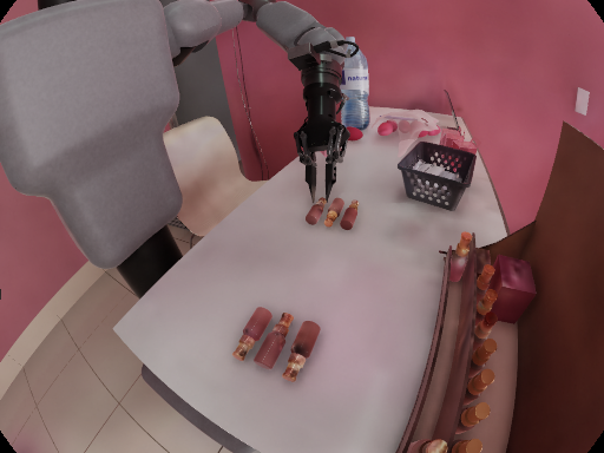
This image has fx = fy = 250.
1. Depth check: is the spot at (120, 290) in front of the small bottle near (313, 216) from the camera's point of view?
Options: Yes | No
No
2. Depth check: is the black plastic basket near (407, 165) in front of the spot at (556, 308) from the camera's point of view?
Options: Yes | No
No
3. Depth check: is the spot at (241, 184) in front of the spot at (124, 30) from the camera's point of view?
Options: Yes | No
No
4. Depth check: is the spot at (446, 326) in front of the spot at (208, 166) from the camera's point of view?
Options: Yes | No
Yes
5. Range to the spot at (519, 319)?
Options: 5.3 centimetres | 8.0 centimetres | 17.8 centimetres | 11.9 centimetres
17.8 centimetres
